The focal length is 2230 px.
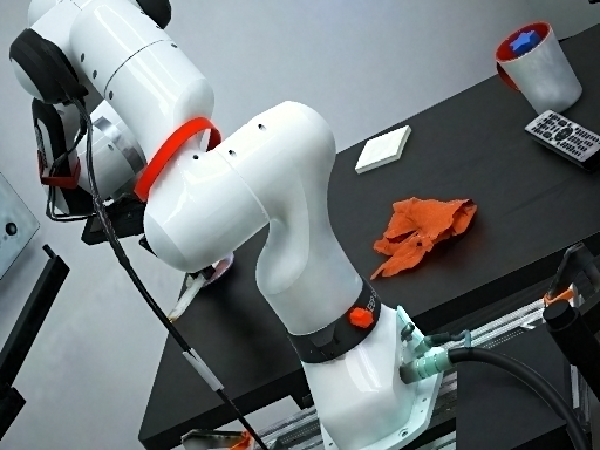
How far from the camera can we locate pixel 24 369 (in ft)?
12.323

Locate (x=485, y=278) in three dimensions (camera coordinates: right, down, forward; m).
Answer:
(0.244, 0.070, 2.925)

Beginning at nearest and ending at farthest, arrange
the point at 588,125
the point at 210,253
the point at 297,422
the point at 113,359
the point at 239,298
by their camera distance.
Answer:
the point at 210,253
the point at 297,422
the point at 588,125
the point at 239,298
the point at 113,359

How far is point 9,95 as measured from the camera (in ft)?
12.631

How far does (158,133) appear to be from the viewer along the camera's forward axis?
2647 millimetres

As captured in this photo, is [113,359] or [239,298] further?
[113,359]

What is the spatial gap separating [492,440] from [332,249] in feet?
1.008

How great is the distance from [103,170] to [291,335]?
0.547 meters

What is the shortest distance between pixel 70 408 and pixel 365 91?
1122 millimetres

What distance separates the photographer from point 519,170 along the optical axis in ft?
10.232

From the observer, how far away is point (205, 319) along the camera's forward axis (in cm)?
331.6

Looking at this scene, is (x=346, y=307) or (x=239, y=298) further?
(x=239, y=298)

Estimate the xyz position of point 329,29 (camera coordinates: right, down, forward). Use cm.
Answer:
(6.1, -40.0, 456.6)

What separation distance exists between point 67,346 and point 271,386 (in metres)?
0.879

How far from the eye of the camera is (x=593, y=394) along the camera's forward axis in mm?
2548

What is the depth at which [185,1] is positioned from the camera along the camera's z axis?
13.924ft

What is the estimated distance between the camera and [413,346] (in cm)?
275.4
